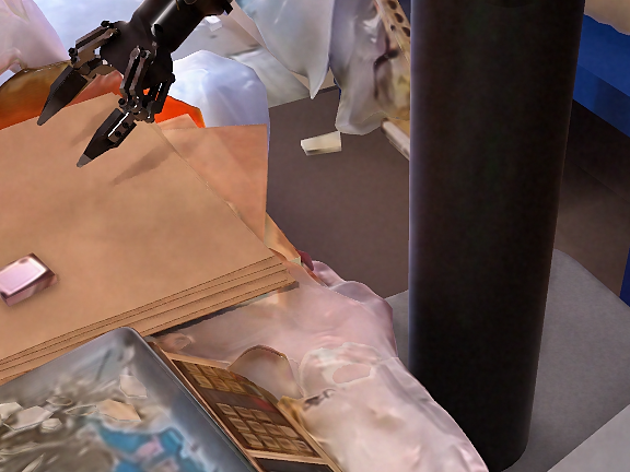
Say whether the small rectangular block at [15, 280] sits closer to the lens than the scale tray at [163, 444] does. Return a boolean.
Answer: false
what is distance between the loose tan sheet at [225, 162] and the scale tray at [163, 444]
In centimetres, please.
Answer: 41.3 centimetres
Need depth of the pale flakes at [18, 417] from the camera. In centimetres, please.
Answer: 61.1 centimetres
How much farther than the spot at [277, 410] is the loose tan sheet at [225, 162] from the camera in centimetres?
Answer: 23.8 centimetres
Are the camera and the spot at [222, 121] separated by more than 300 centimetres? Return a boolean.
Answer: false
Which lies at the greater depth: the spot at [609, 6] or the spot at [137, 250]?
Answer: the spot at [609, 6]
